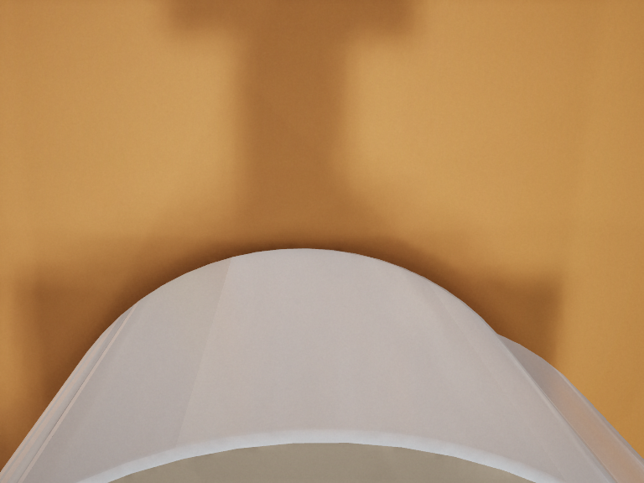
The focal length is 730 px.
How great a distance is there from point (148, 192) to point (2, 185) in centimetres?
2.6

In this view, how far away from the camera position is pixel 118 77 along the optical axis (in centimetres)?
13.0

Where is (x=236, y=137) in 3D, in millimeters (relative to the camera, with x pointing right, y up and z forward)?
(-16, 19, 134)

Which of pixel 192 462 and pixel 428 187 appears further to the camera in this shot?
pixel 428 187

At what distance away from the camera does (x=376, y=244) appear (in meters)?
0.141

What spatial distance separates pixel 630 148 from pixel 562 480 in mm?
88

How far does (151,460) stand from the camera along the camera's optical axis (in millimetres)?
66

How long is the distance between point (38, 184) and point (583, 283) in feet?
0.349

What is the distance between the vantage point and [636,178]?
14.0 cm

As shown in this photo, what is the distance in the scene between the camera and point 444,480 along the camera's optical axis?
6.7 cm

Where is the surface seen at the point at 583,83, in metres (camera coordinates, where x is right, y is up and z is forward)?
(0.048, 0.029, 0.135)

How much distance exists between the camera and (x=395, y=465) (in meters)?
0.067

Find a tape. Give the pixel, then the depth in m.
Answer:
(455, 374), 0.087 m

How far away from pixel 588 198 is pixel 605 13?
1.34 inches

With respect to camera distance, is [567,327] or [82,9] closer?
[82,9]

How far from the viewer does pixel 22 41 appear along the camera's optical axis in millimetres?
127

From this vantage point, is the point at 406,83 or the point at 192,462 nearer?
the point at 192,462

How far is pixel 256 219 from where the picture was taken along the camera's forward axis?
0.453 ft
